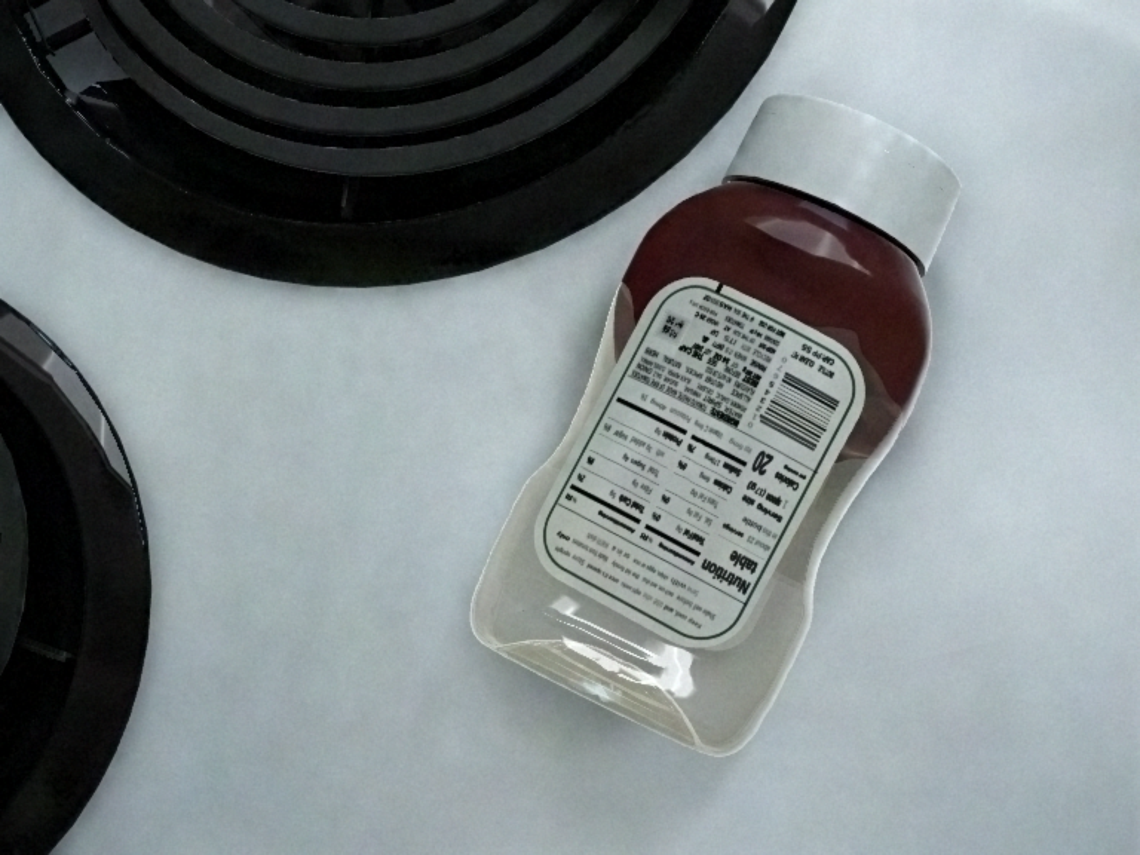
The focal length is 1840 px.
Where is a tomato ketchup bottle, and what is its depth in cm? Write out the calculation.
Position in the image: (781, 383)
Edge pixels: (595, 703), (835, 206)
Span in the image = √((835 − 595)² + (703 − 206)²) = 552 px
Actual span ≈ 12.3 cm
Depth = focal length × actual span ÷ span in the image = 1840 × 12.3 ÷ 552 = 41.0 cm
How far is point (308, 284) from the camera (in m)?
0.481
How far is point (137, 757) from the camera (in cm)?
46.9
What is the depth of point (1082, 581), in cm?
45.0
